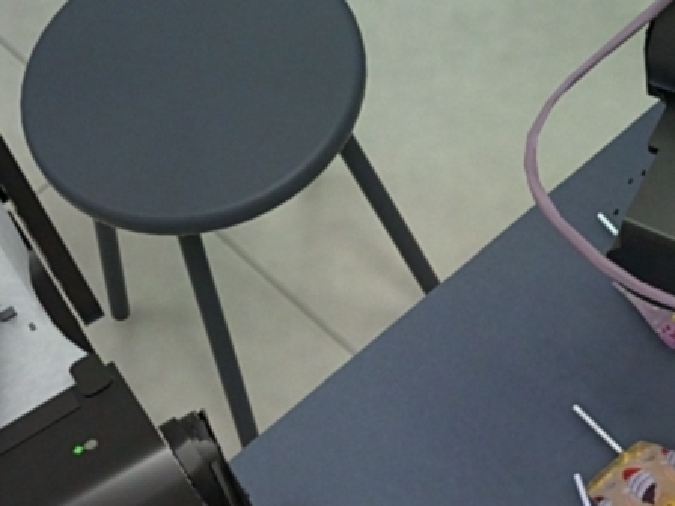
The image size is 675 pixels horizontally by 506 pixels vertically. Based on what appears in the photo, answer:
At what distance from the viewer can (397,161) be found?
2225 mm

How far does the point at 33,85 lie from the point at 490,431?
0.729 m

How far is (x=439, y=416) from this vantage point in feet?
4.000

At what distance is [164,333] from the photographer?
2.157 meters

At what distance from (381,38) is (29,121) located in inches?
26.40

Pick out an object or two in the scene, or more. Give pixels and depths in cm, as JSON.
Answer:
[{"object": "yellow wrapped flat lollipop", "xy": [653, 490], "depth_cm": 115.8}]

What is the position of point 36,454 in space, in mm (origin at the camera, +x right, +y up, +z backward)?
(-97, -65, -627)

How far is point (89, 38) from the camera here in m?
1.793

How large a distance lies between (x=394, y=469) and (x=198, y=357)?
0.947 m

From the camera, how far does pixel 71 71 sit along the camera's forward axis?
1776 millimetres

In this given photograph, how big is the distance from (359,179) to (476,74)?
1.519ft

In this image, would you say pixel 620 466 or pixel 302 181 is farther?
pixel 302 181

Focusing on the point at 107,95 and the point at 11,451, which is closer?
the point at 11,451

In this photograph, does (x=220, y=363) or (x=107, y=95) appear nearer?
(x=107, y=95)

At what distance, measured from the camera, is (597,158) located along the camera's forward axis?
130.0 centimetres

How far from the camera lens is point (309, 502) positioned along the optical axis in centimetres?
120.3

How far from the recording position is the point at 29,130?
1.750 meters

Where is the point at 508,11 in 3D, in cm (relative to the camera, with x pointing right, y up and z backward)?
(20.5, 29.0, -231.1)
